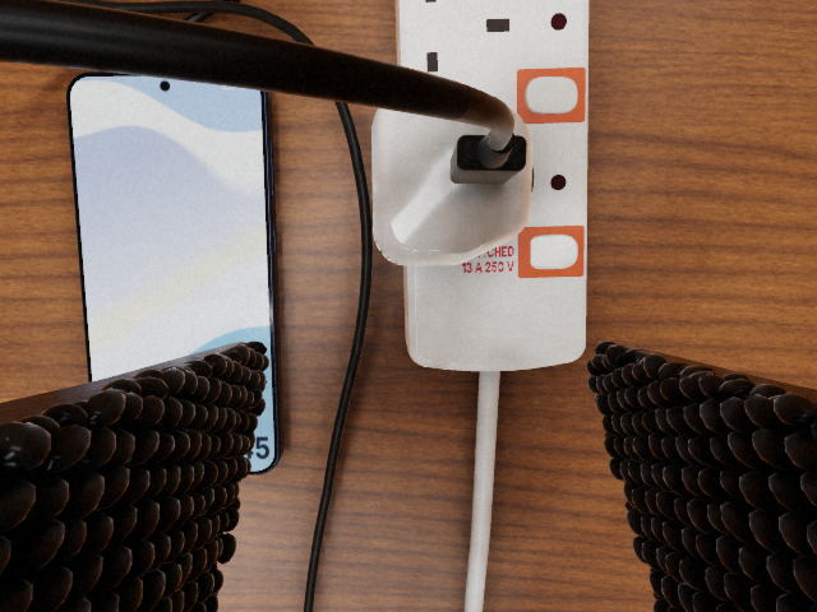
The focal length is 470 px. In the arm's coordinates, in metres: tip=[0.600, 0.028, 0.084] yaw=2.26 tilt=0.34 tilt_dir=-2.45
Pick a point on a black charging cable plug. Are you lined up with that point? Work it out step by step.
Black charging cable plug: at (488, 163)
Where the gripper would land: (419, 322)
Gap right in the image ≈ 0.014 m
Gap up in the image ≈ 0.043 m
Image right, in the arm's axes = (cos(yaw), sin(yaw)) = (cos(2.26), sin(2.26)) = (-0.636, 0.772)
Image up, in the arm's axes = (-sin(yaw), cos(yaw)) = (-0.772, -0.636)
Move = gap right × image right + gap up × image up = 0.014 × (-0.636, 0.772) + 0.043 × (-0.772, -0.636) = (-0.042, -0.017) m
Goal = tip + move = (0.600, 0.028) + (-0.042, -0.017) = (0.558, 0.011) m
Length of the move = √((-0.042)² + (-0.017)²) = 0.045 m
Lined up (within 0.02 m)? 0.045 ≥ 0.02, so no
